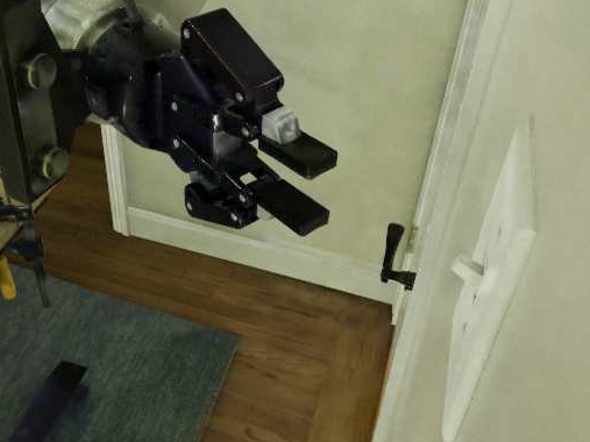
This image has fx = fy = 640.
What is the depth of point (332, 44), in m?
1.602
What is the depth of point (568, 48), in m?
0.226
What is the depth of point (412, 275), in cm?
84.8
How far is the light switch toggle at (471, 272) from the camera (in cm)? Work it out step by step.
Actual size ≈ 1.4 cm
Edge pixels: (457, 257), (480, 281)
Apparent size = √((480 - 457)² + (281 - 257)²) = 33 px
Depth = focal length · actual size / apparent size = 640 · 1.4 / 33 = 27.2 cm
